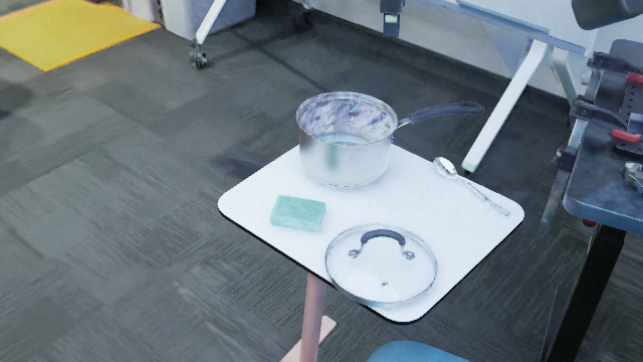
Q: What's the distance to the green sponge @ 298,214 from the camera position?
A: 3.4 feet
Q: Q: distance between the glass pot lid @ 361,275 and the silver spoon @ 445,168?
A: 1.1 feet
Q: Distance from camera to the point at 244,95: does it exceed 20 feet?
A: No
Q: Distance of the silver spoon @ 445,168 from the lens?
A: 3.9 feet
Q: The silver pot @ 350,152 and the point at 248,119: which is further from the camera?
A: The point at 248,119
Q: Let me know the depth of the point at 589,270.
A: 4.1 feet
